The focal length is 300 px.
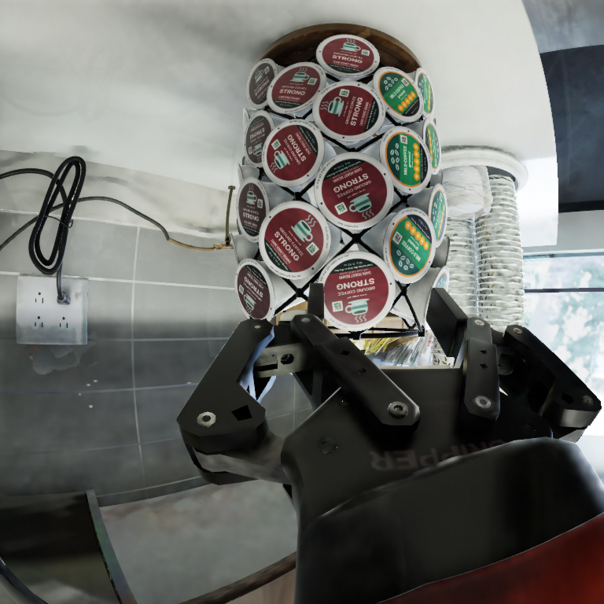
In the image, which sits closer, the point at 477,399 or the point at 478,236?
the point at 477,399

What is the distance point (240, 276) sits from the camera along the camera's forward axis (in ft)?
0.74

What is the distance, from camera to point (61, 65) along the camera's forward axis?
17.7 cm

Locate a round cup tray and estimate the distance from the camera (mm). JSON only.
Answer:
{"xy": [517, 174], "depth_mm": 372}

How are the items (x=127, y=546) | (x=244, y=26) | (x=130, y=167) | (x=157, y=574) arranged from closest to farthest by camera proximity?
(x=244, y=26), (x=157, y=574), (x=127, y=546), (x=130, y=167)

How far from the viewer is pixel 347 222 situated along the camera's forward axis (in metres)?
0.18

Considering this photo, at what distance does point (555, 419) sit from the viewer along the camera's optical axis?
0.07 m

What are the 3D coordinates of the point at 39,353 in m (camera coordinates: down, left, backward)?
(0.085, 0.433, -0.362)

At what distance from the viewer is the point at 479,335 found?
4.20 inches

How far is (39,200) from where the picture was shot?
0.35 metres

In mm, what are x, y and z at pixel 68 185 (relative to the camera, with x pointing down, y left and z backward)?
(-198, 398, -380)

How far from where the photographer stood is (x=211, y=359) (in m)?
0.60

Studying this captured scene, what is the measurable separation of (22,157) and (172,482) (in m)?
0.68

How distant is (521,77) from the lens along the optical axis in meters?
0.20

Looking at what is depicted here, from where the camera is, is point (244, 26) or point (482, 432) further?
point (244, 26)

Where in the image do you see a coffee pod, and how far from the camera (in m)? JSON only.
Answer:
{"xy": [362, 291], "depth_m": 0.180}

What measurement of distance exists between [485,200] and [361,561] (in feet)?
1.59

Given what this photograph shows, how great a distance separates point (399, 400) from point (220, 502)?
1.999 ft

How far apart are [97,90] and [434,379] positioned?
424 mm
